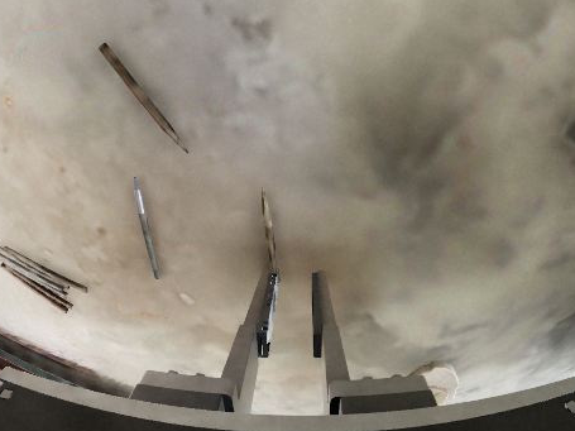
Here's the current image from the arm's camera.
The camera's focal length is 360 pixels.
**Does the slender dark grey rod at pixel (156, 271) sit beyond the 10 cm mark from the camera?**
Yes.

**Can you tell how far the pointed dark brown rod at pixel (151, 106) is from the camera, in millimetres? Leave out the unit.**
148

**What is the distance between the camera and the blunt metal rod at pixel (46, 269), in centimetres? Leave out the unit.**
22.2

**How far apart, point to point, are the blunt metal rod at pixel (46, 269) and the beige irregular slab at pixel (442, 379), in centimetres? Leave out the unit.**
34.6

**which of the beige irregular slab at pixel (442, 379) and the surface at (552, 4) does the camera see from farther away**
beige irregular slab at pixel (442, 379)

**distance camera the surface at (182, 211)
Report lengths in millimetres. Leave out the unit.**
189

